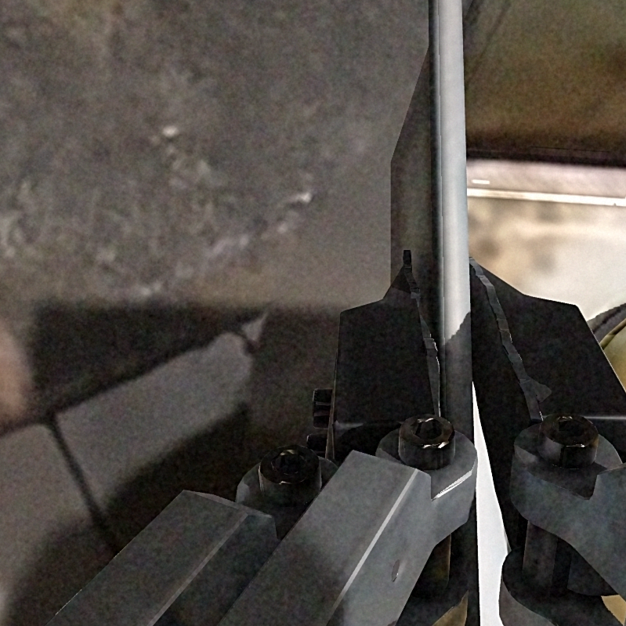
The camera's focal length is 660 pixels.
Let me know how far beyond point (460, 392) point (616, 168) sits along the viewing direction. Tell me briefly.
Close to 3.3 in.

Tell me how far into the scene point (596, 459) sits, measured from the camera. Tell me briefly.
2.4 in or so.

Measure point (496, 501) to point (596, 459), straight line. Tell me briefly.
Around 4.0 in, point to point.

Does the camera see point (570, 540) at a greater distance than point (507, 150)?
nope

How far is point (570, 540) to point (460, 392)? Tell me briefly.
Looks like 1.3 in.

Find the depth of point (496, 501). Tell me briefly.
It's roughly 6.1 in from the lens.

